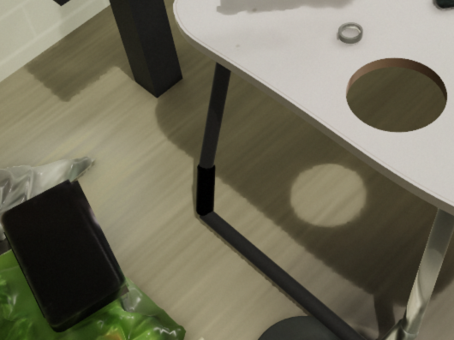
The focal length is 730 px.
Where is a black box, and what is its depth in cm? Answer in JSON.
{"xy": [54, 257], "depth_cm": 72.7}
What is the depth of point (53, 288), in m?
0.704
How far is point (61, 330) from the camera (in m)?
0.685
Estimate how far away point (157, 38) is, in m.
0.860
